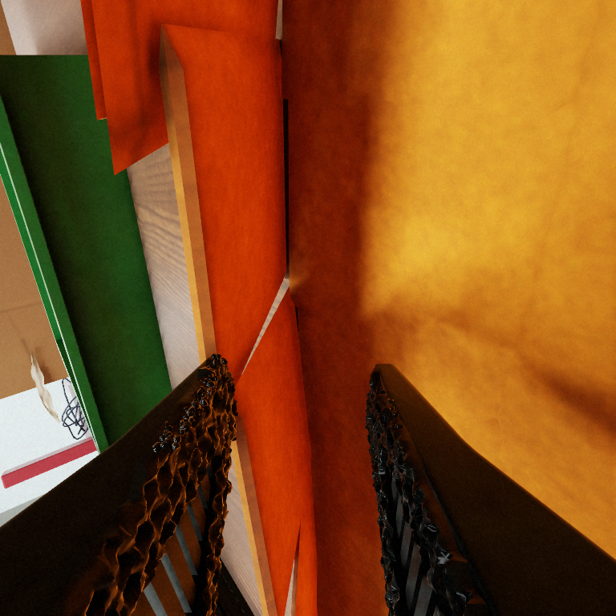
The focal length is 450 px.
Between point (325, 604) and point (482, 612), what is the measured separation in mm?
237

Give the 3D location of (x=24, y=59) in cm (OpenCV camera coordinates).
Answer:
(-17.5, -15.3, 27.6)

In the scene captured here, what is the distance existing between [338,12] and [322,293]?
0.08m

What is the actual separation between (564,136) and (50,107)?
1.048ft

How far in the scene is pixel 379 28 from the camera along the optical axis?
100 mm

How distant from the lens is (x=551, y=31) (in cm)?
7.2

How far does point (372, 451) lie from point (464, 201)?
56mm

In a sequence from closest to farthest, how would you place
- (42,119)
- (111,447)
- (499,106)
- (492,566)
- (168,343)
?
(492,566), (111,447), (499,106), (42,119), (168,343)

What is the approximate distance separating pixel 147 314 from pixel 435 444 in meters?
0.36

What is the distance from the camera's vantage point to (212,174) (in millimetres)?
86

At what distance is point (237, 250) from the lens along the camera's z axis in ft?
0.35

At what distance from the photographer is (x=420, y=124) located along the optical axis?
9.8 centimetres

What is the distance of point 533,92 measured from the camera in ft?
0.25

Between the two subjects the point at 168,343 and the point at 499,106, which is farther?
the point at 168,343

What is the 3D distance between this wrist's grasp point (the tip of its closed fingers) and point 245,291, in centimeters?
3.1

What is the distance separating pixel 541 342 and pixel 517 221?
24 mm

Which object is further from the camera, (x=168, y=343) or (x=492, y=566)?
(x=168, y=343)

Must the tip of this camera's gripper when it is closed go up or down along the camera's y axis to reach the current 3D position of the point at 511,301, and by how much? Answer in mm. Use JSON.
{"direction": "up", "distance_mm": 18}

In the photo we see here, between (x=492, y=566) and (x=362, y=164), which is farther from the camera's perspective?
(x=362, y=164)

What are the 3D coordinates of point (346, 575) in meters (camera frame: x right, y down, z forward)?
(0.017, 0.120, 0.201)

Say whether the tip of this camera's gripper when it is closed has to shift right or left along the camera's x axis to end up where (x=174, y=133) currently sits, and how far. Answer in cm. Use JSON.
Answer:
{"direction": "left", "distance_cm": 2.1}

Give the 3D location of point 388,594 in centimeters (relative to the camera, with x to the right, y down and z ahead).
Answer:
(1.4, 5.0, 7.8)

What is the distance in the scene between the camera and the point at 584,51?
2.77 inches

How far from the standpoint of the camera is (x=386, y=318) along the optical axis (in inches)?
4.99

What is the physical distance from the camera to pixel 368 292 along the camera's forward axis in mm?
130

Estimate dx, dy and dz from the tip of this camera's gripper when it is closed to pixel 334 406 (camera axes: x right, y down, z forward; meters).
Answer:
(0.011, 0.019, 0.068)

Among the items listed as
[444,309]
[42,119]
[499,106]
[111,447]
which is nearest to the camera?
[111,447]
